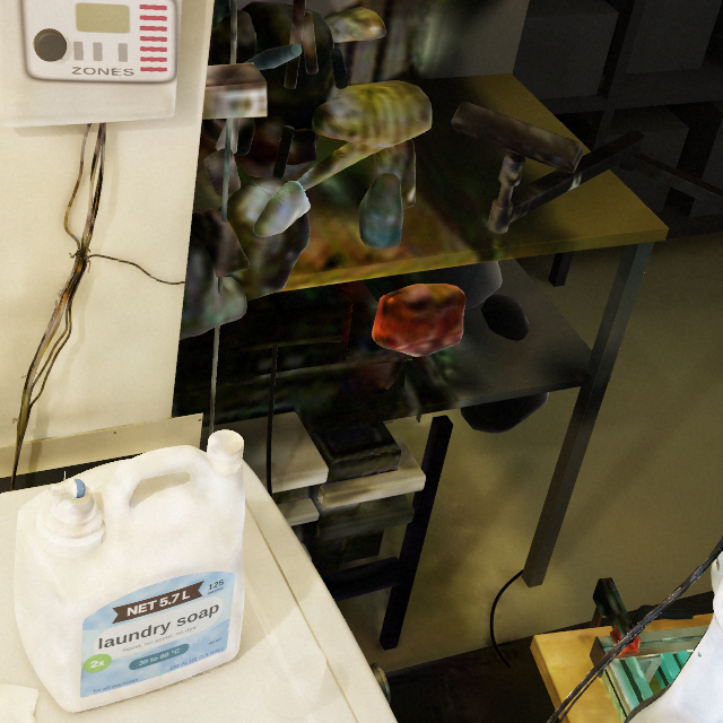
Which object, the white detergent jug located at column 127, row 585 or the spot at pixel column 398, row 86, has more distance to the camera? the spot at pixel column 398, row 86
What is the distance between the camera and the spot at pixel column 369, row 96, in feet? 7.4 ft
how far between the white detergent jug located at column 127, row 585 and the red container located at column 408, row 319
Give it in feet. 3.3 ft
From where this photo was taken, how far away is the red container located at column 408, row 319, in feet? 7.5 ft
